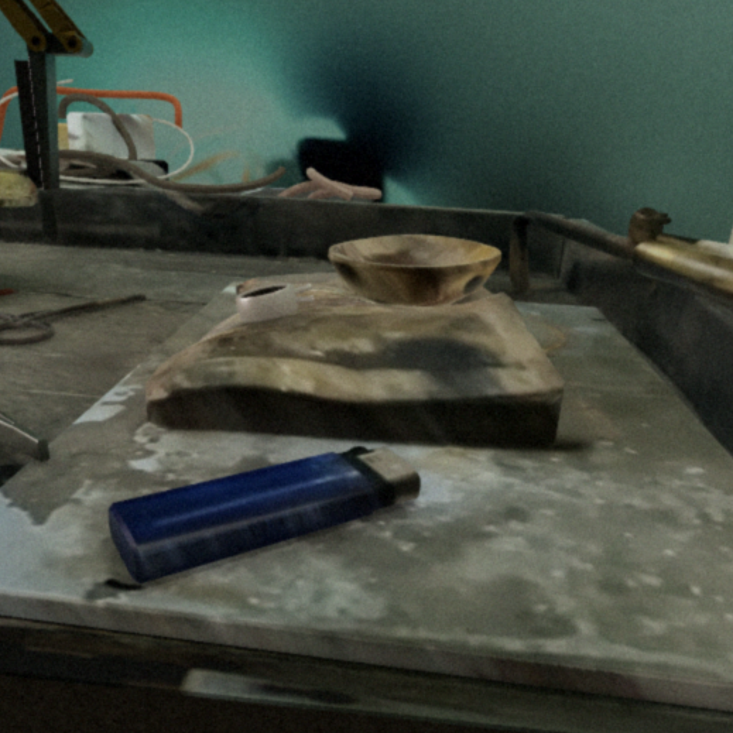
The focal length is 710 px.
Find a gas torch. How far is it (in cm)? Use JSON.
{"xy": [663, 260], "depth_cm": 30.7}
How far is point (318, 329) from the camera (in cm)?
25.1
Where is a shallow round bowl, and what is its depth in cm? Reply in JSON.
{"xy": [420, 284], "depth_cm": 30.0}
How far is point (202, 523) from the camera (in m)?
0.166
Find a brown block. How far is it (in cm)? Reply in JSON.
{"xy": [376, 377], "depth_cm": 24.1}
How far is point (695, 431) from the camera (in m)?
0.260
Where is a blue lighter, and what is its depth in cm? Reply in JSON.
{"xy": [305, 489], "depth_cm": 18.4}
